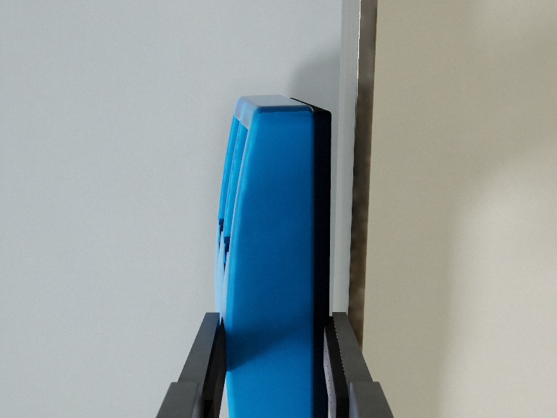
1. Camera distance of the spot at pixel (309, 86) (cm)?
22.8 cm
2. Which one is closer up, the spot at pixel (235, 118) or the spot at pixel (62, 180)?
the spot at pixel (235, 118)
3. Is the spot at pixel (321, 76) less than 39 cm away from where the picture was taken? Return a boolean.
true
